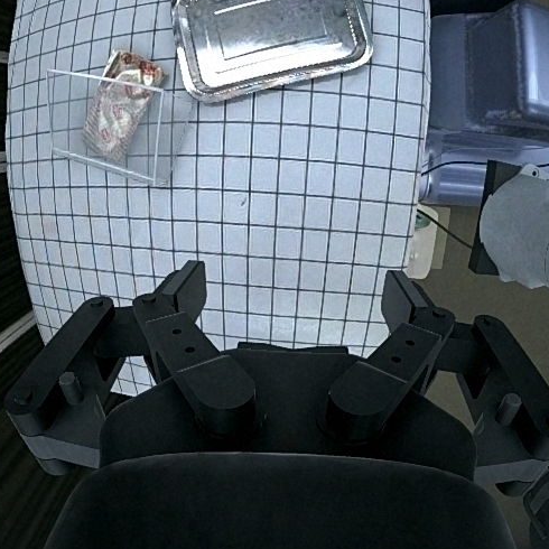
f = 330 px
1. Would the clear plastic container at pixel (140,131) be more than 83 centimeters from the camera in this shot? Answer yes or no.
No
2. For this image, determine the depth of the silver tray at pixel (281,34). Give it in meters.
About 0.354 meters.
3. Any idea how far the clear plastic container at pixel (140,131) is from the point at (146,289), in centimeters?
That's roughly 25.9 centimeters.
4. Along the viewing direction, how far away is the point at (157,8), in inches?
Depth: 13.8 inches.
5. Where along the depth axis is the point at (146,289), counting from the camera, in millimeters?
519 millimeters.
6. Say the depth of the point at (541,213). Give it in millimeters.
Somewhere near 297 millimeters.
